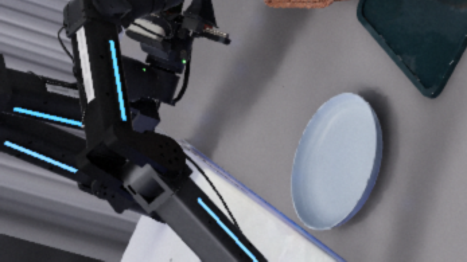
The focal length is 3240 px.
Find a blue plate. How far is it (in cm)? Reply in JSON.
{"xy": [318, 198], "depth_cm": 455.4}
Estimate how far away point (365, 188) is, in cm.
442.7
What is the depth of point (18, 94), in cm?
459.9
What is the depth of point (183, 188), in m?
4.286
